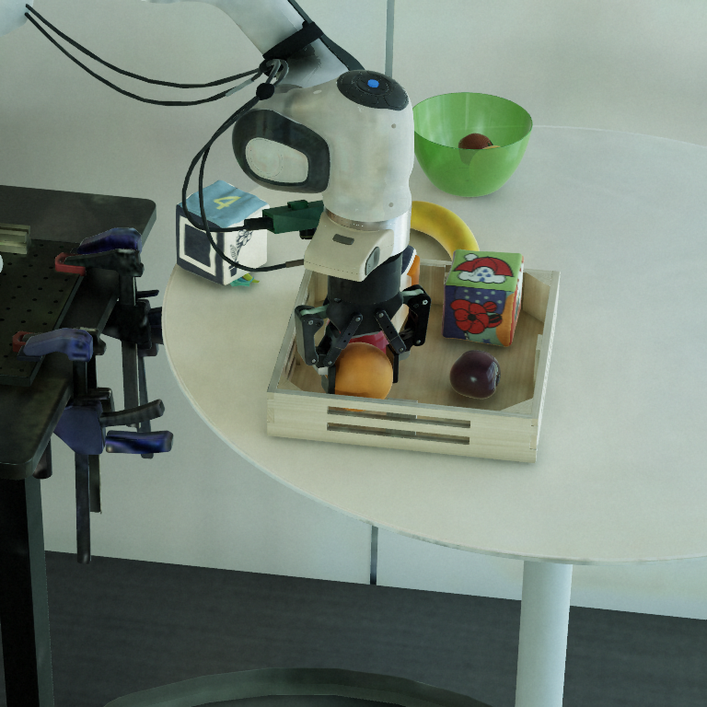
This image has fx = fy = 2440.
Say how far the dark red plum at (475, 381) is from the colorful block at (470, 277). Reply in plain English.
I'd say 0.14m.
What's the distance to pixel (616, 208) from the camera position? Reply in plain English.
The camera is 2.97m from pixel (616, 208).
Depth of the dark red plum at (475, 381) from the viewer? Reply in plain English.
The dark red plum at (475, 381) sits about 2.57m away.
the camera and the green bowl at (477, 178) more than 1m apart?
Yes
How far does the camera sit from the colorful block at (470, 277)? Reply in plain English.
Somewhere near 2.65m.
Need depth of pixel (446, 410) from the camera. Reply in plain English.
The depth is 2.49m.
